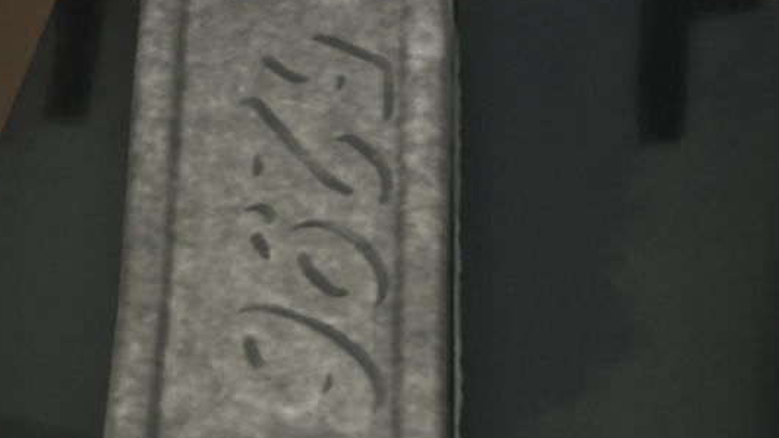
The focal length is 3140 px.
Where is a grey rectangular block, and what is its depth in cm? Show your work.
Location: (229, 393)
Endpoints: (124, 232), (460, 232)
Size in pixels = 460 - 124 = 336 px
Physical size ≈ 5.3 cm
Distance from the camera = focal length · physical size / size in pixels = 3140 · 5.3 / 336 = 49.5 cm
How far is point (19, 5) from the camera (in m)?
1.24
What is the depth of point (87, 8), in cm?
54.4
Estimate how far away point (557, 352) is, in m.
0.50
